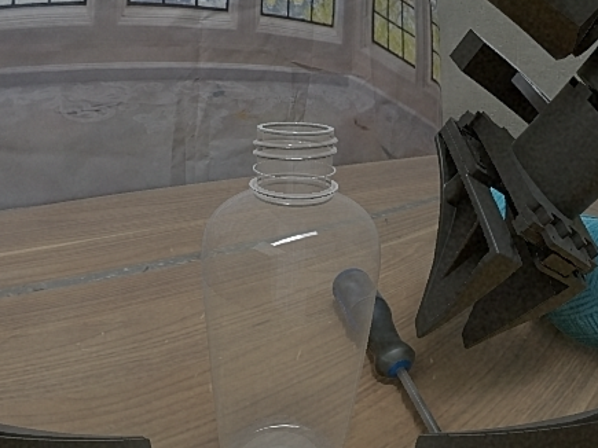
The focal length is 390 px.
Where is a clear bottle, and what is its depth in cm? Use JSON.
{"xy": [318, 259], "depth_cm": 10.3}
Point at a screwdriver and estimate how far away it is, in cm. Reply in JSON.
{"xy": [391, 351], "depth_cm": 22.2}
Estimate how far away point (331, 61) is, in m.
0.736
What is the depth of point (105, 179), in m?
0.587
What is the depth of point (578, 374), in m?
0.204
